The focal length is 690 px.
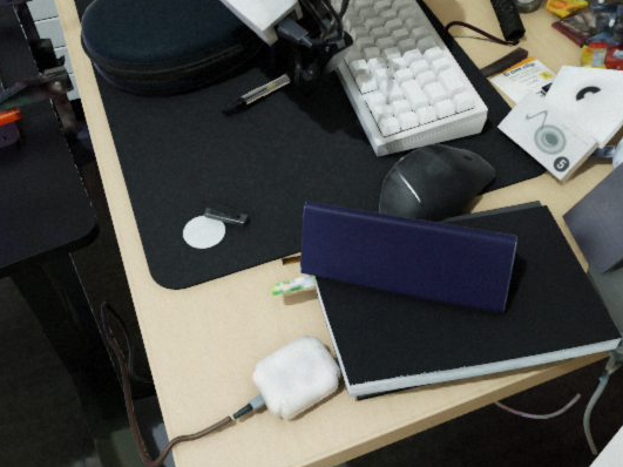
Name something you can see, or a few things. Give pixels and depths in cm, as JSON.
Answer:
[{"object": "pen", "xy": [283, 80], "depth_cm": 74.8}, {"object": "small white box", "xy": [547, 122], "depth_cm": 66.7}, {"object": "dark blue case", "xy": [407, 249], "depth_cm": 53.4}, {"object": "dark grey computer mouse", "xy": [459, 173], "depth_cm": 62.1}]

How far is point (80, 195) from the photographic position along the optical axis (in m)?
0.715

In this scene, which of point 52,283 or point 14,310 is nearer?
point 52,283

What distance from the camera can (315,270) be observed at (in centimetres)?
56.1

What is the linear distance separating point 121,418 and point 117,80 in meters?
0.716

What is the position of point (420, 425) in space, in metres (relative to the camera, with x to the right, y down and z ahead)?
(0.084, 0.147, 0.531)

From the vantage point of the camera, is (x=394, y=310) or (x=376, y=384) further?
(x=394, y=310)

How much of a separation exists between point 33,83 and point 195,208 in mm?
256

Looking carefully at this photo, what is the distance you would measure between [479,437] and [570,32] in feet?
2.557

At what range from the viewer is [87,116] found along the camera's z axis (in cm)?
73.9

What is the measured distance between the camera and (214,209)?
0.631m

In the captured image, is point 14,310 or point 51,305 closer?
point 51,305

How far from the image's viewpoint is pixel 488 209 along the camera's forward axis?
0.647 metres

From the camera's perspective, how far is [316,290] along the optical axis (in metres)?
0.596

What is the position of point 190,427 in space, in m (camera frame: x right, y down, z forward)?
(-0.090, 0.145, 0.523)

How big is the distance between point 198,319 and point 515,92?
0.419 metres

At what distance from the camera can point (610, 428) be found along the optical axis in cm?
128.7

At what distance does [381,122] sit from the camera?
2.216 feet
